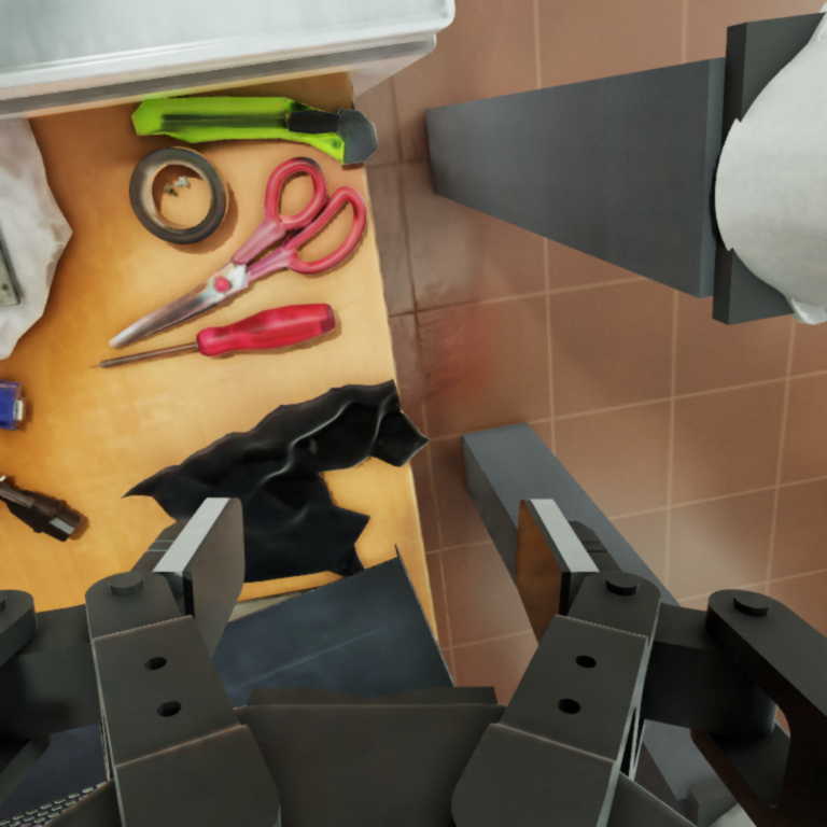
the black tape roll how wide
2.4 inches

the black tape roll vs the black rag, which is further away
the black rag

